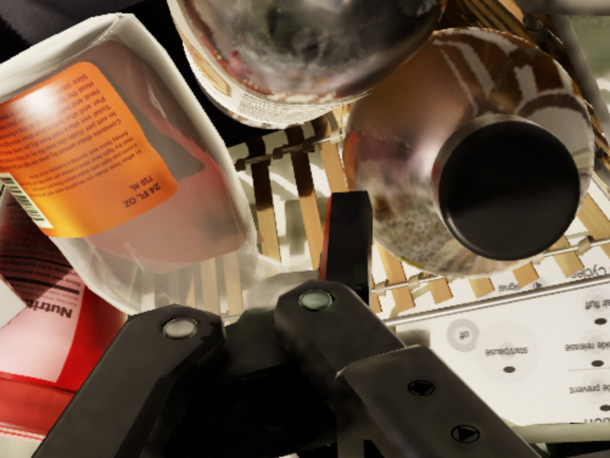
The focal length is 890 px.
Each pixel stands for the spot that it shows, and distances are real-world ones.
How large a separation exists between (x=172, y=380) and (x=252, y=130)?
0.304 meters

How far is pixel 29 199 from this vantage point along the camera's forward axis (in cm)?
33.2

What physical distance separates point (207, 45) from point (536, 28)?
8.7 cm

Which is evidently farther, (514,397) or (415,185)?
(514,397)

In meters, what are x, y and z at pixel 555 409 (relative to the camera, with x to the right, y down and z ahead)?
(0.135, 0.098, 0.472)

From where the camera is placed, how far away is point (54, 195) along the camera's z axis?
1.052ft

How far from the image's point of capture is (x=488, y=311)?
0.479 metres

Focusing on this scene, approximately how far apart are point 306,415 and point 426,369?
0.098 ft

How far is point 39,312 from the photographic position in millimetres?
372

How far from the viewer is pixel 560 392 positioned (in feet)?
1.546

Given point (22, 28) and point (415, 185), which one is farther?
point (22, 28)

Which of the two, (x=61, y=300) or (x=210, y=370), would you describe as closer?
(x=210, y=370)

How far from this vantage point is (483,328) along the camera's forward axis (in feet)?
1.572

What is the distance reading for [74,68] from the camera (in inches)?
11.69

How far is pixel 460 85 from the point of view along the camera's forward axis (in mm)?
217

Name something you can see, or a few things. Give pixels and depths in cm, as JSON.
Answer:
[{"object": "clear bottle", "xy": [88, 162], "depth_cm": 31.0}]

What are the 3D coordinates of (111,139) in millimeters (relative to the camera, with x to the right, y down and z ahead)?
(-65, -30, 307)

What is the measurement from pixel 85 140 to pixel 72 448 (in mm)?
221
